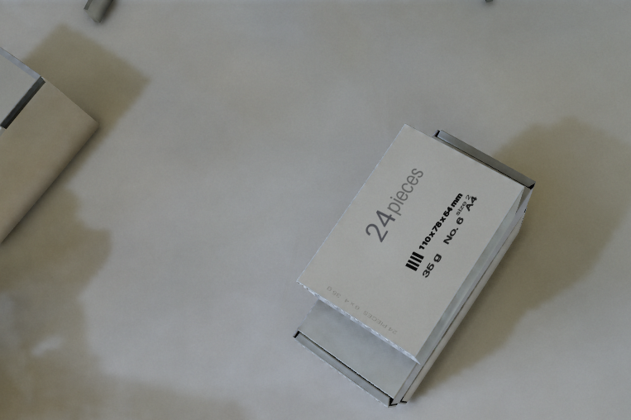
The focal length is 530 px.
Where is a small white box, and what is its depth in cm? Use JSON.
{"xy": [370, 253], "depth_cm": 29.1}
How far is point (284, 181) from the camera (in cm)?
48.5
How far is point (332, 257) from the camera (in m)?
0.293
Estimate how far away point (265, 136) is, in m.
0.500
